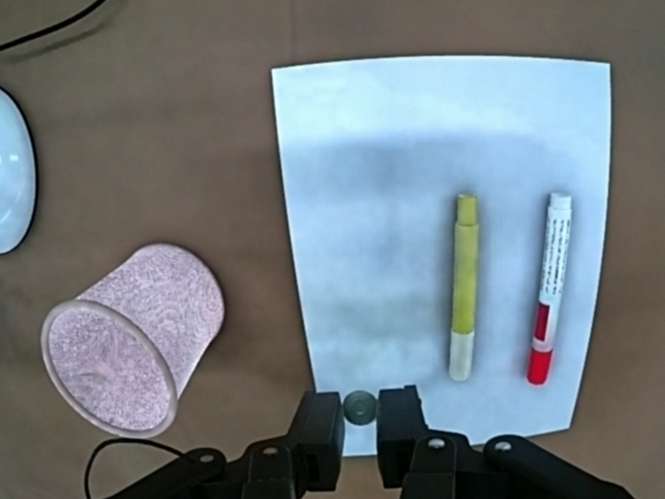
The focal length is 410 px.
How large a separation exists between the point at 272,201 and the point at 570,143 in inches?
7.56

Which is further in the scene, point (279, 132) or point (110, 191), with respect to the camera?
point (110, 191)

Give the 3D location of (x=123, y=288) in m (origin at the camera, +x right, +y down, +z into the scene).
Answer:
(-0.113, 0.020, 0.203)

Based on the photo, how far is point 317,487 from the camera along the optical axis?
0.12m

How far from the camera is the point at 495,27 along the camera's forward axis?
0.683 ft

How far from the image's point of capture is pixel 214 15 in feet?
0.72

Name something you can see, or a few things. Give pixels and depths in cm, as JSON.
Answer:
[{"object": "yellow highlighter", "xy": [462, 239], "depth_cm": 23.8}, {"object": "white lamp", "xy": [1, 147], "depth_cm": 23.0}, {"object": "pale pink pen cup", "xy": [180, 314], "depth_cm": 22.2}, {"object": "red-capped white pen", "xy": [556, 268], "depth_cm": 23.6}]

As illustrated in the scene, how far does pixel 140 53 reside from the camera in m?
0.23

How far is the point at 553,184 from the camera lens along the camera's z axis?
0.766ft

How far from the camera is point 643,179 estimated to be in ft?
0.75

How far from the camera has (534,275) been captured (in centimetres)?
25.4

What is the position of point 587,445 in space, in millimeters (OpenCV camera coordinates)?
(237, 188, 308)

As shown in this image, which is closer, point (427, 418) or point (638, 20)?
point (638, 20)

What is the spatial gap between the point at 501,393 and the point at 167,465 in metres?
0.26

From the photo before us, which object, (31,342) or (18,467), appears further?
(18,467)

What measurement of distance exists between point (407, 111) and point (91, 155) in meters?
0.21

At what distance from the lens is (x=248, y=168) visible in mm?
249

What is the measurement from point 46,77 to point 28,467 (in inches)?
18.55
